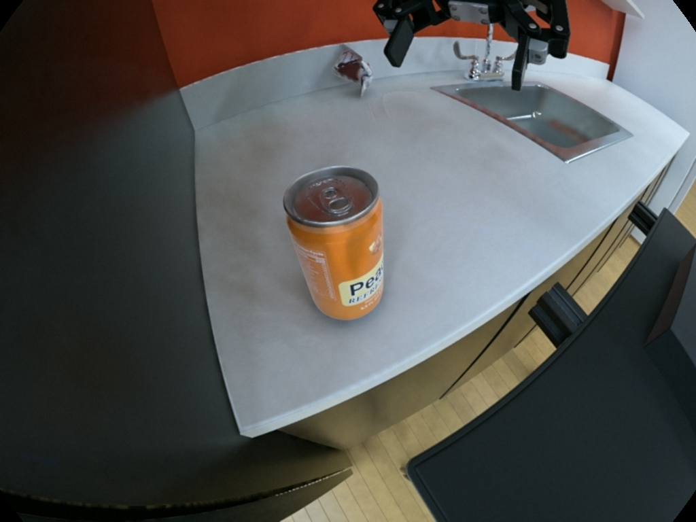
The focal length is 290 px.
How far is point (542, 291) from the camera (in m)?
0.38
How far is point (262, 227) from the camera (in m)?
0.29
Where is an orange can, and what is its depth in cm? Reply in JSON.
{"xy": [345, 234], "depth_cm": 14.2}
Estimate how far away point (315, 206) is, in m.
0.15
